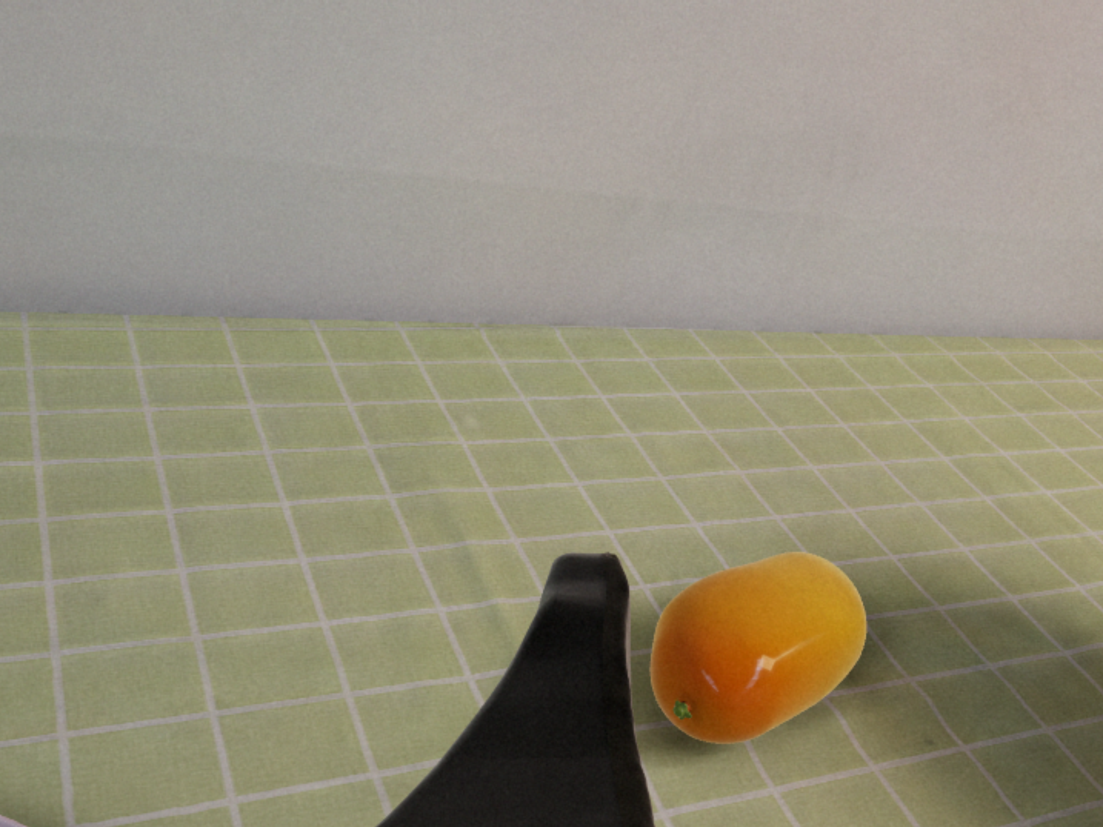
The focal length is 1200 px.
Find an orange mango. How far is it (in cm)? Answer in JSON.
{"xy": [734, 643], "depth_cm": 43.2}
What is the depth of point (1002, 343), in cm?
86.8
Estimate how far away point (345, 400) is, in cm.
60.3
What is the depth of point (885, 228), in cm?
77.9
